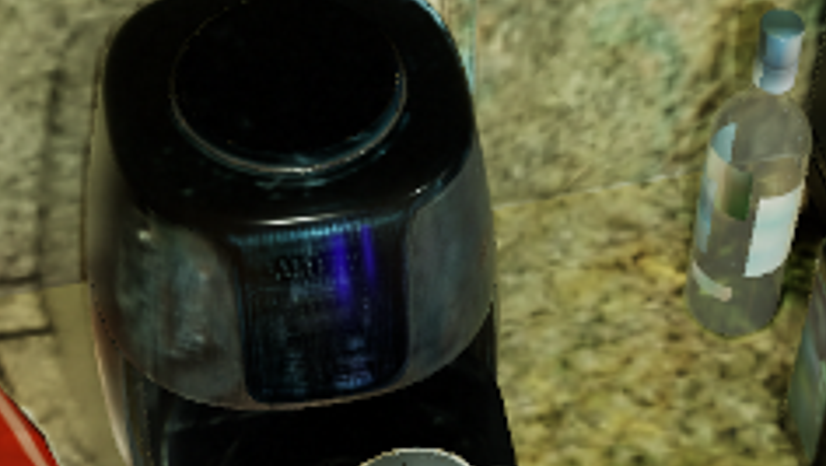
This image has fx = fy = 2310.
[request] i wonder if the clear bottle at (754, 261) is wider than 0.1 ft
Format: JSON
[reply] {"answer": true}
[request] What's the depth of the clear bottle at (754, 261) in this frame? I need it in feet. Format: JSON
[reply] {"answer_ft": 6}
